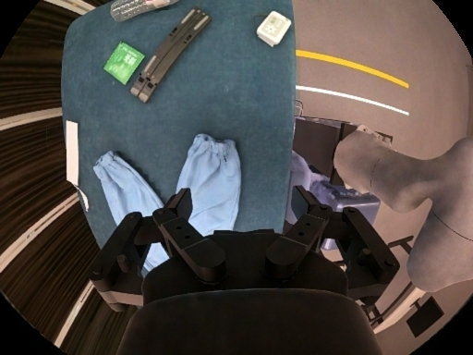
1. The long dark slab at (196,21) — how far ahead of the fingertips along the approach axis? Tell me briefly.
25.6 cm.
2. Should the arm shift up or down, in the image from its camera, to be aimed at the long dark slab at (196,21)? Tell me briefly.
Up in the wrist-cam view.
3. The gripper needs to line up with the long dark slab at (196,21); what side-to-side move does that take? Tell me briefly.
Probably 9.7 cm left.
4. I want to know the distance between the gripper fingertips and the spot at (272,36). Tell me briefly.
It's 36.9 cm.
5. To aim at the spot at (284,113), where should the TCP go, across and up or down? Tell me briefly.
Needs 10.5 cm right and 7.4 cm up to point at the spot at (284,113).
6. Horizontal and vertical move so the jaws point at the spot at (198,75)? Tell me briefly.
9.4 cm left and 16.3 cm up, roughly.
